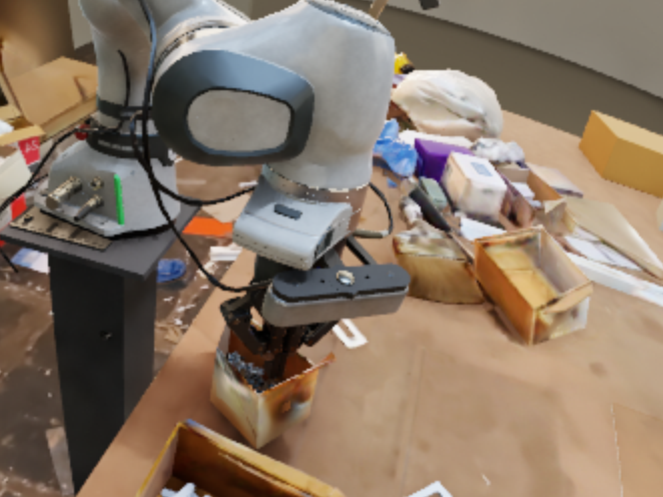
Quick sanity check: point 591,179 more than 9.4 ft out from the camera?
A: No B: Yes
A
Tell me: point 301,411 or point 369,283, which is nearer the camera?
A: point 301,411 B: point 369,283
B
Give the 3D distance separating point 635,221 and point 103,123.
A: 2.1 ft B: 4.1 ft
B
